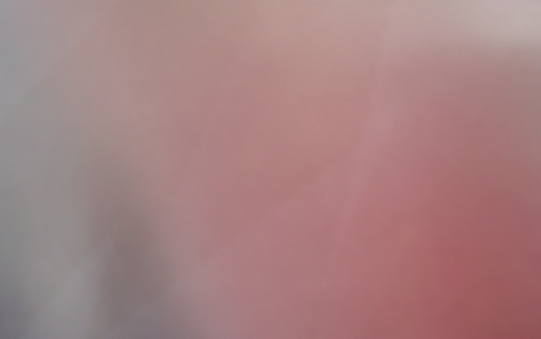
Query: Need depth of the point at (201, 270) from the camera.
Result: 6.2 cm.
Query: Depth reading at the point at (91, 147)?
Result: 6.1 cm.
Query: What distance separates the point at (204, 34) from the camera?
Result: 6.0 cm.
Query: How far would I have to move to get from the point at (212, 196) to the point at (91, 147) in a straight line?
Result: 0.8 cm.
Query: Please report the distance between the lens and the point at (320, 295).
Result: 6.2 cm.
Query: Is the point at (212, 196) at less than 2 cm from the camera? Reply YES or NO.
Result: NO.
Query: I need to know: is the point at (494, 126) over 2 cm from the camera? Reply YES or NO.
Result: YES.
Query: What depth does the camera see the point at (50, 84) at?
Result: 6.0 cm.
